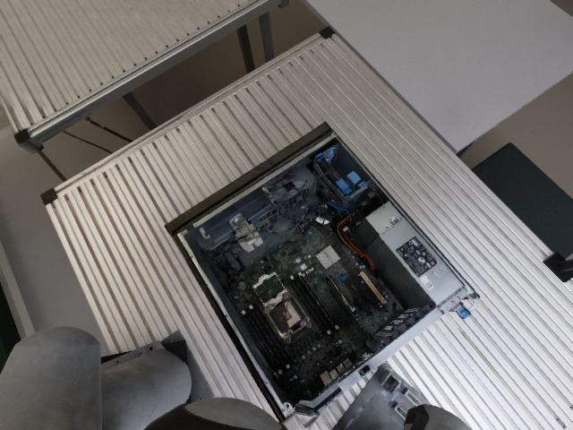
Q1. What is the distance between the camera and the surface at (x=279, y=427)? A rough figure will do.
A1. 21 centimeters

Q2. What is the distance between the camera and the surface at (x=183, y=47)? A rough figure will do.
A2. 104 centimeters

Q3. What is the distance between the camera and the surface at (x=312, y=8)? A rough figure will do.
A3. 107 centimeters

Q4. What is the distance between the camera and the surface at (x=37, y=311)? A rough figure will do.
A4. 162 centimeters

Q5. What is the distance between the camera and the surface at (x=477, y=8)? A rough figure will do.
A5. 102 centimeters

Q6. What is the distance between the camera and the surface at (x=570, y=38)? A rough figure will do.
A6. 96 centimeters

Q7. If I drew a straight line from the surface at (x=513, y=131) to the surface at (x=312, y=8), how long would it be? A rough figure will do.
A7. 138 centimeters

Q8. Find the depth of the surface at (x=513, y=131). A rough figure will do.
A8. 177 centimeters

